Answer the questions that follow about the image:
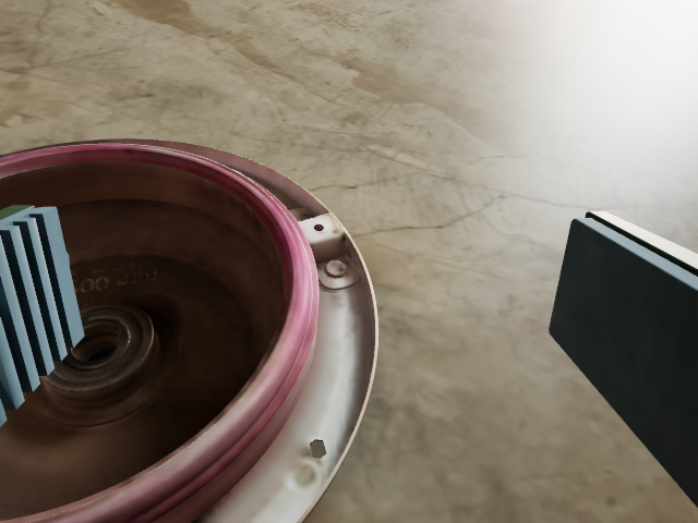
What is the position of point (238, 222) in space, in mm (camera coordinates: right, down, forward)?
(-45, -16, 189)

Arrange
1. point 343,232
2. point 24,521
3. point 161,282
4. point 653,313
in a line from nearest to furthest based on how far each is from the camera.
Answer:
point 653,313, point 24,521, point 343,232, point 161,282

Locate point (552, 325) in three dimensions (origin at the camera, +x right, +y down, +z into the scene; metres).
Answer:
(0.037, 0.012, 0.086)

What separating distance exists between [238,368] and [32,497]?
0.070 m

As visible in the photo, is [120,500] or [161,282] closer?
[120,500]

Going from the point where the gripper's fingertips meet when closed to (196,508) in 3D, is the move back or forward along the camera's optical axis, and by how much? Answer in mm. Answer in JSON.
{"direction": "forward", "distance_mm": 31}

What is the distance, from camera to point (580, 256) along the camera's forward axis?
76mm

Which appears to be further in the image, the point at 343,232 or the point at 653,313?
the point at 343,232

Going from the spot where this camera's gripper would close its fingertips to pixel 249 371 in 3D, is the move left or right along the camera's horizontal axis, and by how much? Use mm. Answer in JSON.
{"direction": "left", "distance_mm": 32}

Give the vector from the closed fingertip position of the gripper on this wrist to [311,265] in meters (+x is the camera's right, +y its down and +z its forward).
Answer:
(-0.007, -0.001, 0.076)

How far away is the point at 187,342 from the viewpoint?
0.180 metres

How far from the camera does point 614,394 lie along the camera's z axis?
0.221 feet

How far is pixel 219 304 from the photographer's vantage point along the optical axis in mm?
194

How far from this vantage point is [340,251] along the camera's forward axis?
0.181 metres

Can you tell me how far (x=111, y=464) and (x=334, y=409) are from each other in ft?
0.241

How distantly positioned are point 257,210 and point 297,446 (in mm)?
85

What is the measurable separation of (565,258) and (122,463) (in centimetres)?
14.3

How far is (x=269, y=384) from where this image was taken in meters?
0.122

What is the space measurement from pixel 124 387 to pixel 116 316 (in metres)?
0.028

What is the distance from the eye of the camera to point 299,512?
0.119 metres

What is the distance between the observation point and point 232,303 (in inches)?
7.67

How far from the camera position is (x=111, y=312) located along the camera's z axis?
0.173 meters

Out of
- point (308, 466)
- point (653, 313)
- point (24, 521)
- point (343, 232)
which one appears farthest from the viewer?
point (343, 232)

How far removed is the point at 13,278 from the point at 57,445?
11.0 cm

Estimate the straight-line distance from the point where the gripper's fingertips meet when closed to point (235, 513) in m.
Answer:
0.075

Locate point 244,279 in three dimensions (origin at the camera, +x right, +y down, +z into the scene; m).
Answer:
(-0.044, 0.008, 0.196)

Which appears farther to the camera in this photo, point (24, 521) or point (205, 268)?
point (205, 268)
